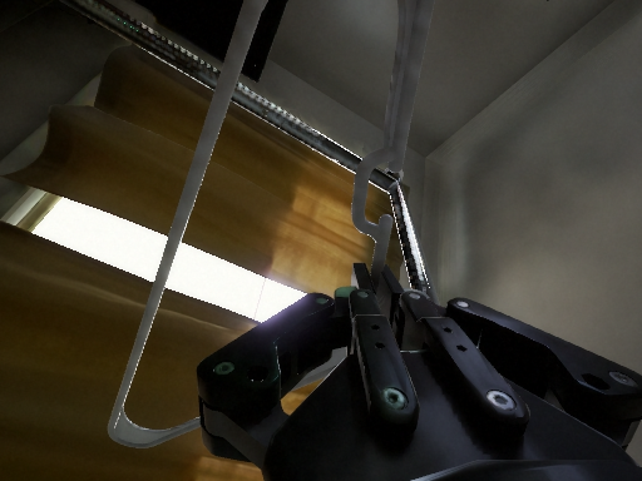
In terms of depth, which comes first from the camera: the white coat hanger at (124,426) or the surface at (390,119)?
The surface at (390,119)
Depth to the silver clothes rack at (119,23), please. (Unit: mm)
Roughly 317 millimetres
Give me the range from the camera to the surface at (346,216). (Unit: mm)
Roughly 1541 millimetres
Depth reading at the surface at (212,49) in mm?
Roughly 1394 millimetres
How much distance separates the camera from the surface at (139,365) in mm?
Roughly 921 millimetres
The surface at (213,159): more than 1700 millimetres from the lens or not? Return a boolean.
False
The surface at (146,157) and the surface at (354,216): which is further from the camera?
The surface at (146,157)
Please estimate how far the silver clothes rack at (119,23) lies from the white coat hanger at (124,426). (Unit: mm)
Roughly 411 millimetres
